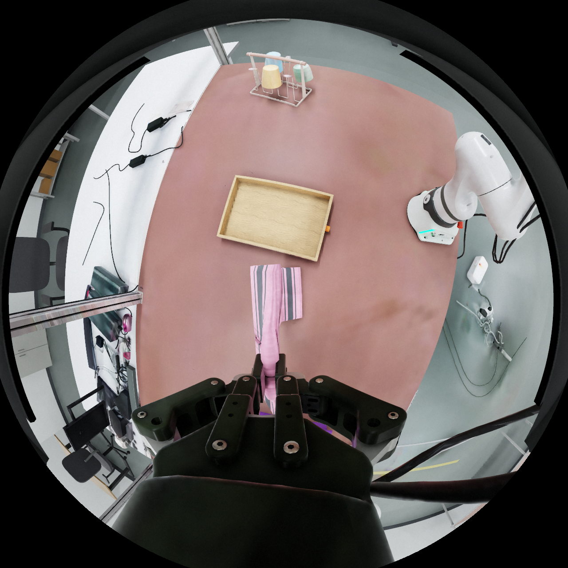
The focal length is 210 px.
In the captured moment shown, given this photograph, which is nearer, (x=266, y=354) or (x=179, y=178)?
(x=266, y=354)

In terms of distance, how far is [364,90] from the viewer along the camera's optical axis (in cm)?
54.9

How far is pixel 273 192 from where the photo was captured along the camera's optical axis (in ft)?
2.025

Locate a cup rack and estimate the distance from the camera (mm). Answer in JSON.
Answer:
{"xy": [289, 59], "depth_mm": 388}

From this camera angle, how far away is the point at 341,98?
1.853ft

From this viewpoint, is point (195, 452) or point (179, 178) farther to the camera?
point (179, 178)

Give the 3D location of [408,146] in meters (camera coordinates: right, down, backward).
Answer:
(0.476, -0.523, -0.560)

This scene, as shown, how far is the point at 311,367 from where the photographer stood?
2.148ft

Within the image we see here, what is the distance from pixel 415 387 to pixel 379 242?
1.912 feet

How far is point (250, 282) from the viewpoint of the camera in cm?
65.0

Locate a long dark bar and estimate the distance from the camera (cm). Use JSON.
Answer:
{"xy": [90, 345], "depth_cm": 74.0}

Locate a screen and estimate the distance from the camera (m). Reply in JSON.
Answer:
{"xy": [100, 414], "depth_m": 0.656}

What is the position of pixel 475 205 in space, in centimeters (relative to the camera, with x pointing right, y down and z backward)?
(48.7, -20.0, -33.5)

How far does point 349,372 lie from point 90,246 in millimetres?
1321

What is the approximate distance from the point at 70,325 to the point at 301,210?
1.500m

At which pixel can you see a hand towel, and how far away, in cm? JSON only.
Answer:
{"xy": [275, 301], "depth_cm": 15.5}

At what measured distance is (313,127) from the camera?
1.932 ft

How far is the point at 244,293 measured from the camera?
65.5 centimetres

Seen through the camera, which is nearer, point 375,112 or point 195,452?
point 195,452

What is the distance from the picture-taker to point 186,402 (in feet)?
0.282

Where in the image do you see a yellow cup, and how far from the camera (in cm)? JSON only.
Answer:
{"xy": [270, 75], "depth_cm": 45.1}

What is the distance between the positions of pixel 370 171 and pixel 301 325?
0.571 m

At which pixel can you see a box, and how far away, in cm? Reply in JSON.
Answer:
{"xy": [291, 224], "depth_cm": 62.1}
